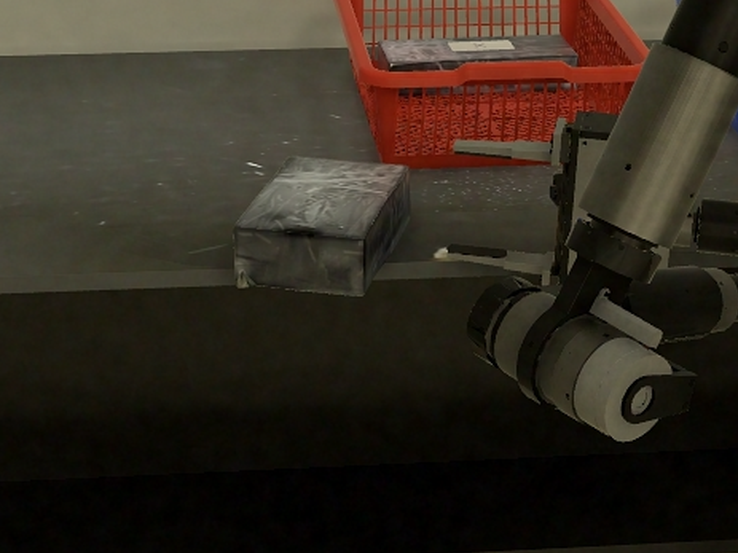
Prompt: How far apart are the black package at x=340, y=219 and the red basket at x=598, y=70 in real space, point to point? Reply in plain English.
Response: Approximately 0.34 m.

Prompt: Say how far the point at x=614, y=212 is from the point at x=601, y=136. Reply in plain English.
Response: I get 0.28 m.

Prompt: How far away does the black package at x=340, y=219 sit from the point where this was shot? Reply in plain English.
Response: Approximately 1.59 m.

